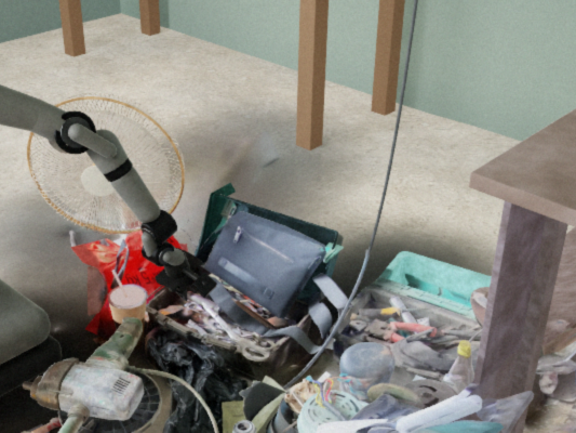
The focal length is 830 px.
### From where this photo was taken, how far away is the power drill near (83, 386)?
4.7 feet.

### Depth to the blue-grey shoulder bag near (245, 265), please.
6.5 feet.

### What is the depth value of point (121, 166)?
5.7 feet.

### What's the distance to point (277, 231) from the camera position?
6.5 feet.

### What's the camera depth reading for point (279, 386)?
5.8 feet.

